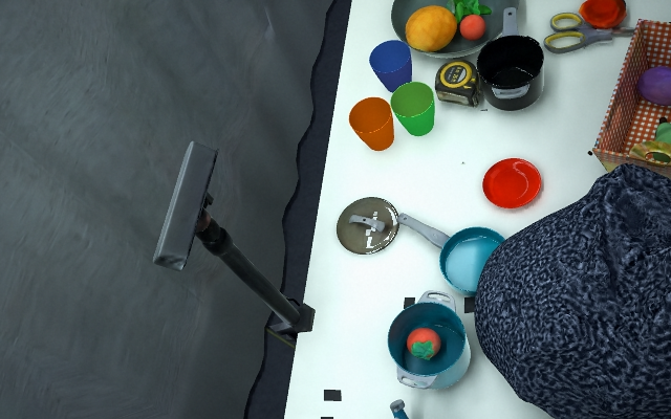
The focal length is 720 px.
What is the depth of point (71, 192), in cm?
131.5
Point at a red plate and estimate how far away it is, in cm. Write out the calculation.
Location: (516, 191)
Opposite edges: (482, 183), (540, 183)
Size in pixels = 540 − 482 = 58 px
Physical size ≈ 9.5 cm
Distance from the camera = focal length × physical size / size in pixels = 720 × 9.5 / 58 = 117.9 cm
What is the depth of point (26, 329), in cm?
122.0
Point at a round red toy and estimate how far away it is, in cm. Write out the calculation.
Location: (428, 340)
Opposite edges: (410, 334), (437, 352)
Size in pixels = √((437 − 410)² + (352 − 334)²) = 32 px
Physical size ≈ 4.8 cm
Distance from the camera = focal length × physical size / size in pixels = 720 × 4.8 / 32 = 108.0 cm
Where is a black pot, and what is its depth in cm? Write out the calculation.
Location: (521, 61)
Opposite edges: (510, 7), (510, 110)
Size in pixels = 110 − 7 = 103 px
Physical size ≈ 19.5 cm
Distance from the camera = focal length × physical size / size in pixels = 720 × 19.5 / 103 = 136.3 cm
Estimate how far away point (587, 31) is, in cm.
131.3
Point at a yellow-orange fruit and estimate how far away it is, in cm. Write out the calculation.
Location: (439, 25)
Opposite edges: (422, 8), (452, 38)
Size in pixels = √((452 − 422)² + (38 − 8)²) = 42 px
Physical size ≈ 8.1 cm
Distance from the camera = focal length × physical size / size in pixels = 720 × 8.1 / 42 = 138.9 cm
